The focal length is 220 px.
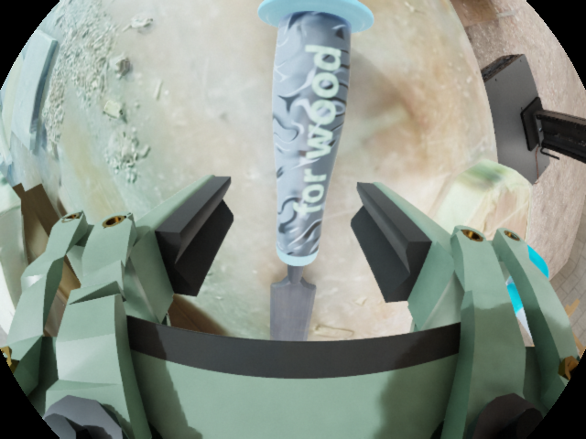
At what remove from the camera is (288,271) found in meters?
0.14

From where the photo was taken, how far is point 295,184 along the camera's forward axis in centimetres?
9.8

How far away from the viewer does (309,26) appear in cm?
6.0

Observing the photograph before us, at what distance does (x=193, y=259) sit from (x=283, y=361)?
1.93 inches

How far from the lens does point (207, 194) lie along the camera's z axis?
70 mm

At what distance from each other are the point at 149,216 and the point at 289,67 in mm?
71

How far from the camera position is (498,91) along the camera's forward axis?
41.3 cm

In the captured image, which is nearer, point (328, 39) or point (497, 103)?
point (328, 39)

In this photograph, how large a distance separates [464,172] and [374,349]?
0.16 metres

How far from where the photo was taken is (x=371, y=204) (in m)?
0.07

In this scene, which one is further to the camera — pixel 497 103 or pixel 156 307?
pixel 497 103

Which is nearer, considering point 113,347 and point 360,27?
point 113,347

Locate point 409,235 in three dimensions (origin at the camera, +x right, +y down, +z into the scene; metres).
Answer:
(0.030, 0.004, 0.051)

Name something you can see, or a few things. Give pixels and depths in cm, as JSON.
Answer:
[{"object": "wood chisel", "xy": [305, 59], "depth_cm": 6.7}]

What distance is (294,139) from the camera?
0.281 feet

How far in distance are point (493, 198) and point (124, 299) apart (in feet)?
0.55

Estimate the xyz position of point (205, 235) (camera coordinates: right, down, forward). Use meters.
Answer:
(-0.030, 0.006, 0.072)

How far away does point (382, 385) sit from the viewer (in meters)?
0.02
